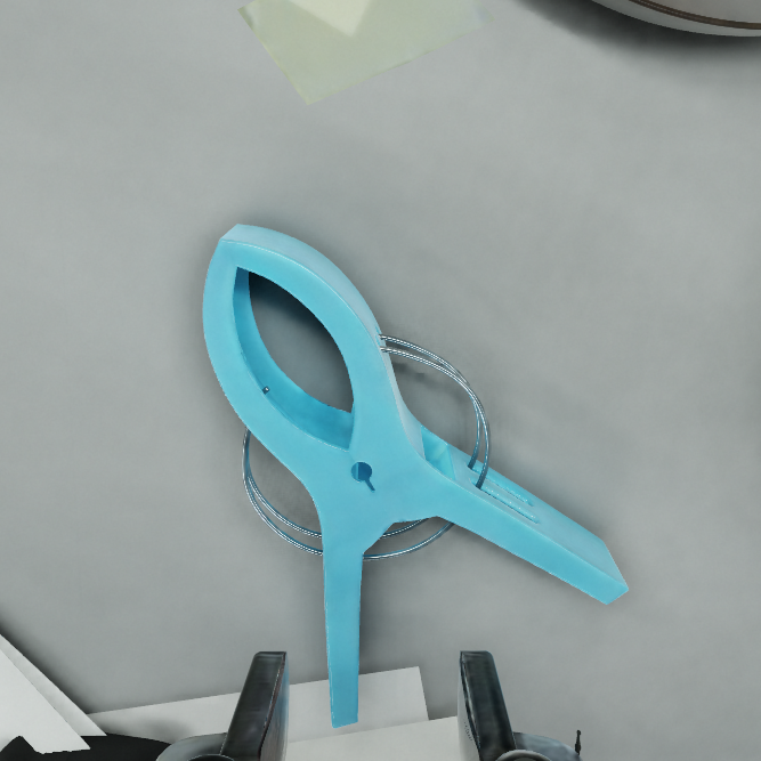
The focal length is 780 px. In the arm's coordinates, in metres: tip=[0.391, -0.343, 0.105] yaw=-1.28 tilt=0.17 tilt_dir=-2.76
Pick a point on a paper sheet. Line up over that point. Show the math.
Paper sheet: at (23, 662)
Spot straight below the gripper: (369, 589)
Gap right in the picture ~ -0.091 m
Gap up in the picture ~ -0.019 m
Picture right, in the arm's axes = (cos(yaw), sin(yaw)) = (cos(-1.28), sin(-1.28)) = (0.287, -0.958)
Picture up, in the arm's axes = (-sin(yaw), cos(yaw)) = (0.958, 0.287)
Move = gap right * picture right + gap up * picture up = -0.091 * (0.287, -0.958) + (-0.019) * (0.958, 0.287) = (-0.044, 0.082) m
New position = tip + move = (0.391, -0.343) + (-0.044, 0.082) = (0.347, -0.261) m
Distance to move = sqrt((-0.044)**2 + 0.082**2) = 0.093 m
Lined up before the move (within 0.02 m)? 0.093 >= 0.02, so no
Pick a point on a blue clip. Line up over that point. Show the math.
Blue clip: at (401, 459)
Spot straight below the gripper: (369, 589)
Gap right in the picture ~ 0.007 m
Gap up in the picture ~ 0.048 m
Picture right, in the arm's axes = (cos(yaw), sin(yaw)) = (cos(-1.28), sin(-1.28)) = (0.287, -0.958)
Picture up, in the arm's axes = (-sin(yaw), cos(yaw)) = (0.958, 0.287)
Move = gap right * picture right + gap up * picture up = 0.007 * (0.287, -0.958) + 0.048 * (0.958, 0.287) = (0.048, 0.007) m
New position = tip + move = (0.391, -0.343) + (0.048, 0.007) = (0.439, -0.336) m
Distance to move = sqrt(0.048**2 + 0.007**2) = 0.049 m
Lined up before the move (within 0.02 m)? 0.049 >= 0.02, so no
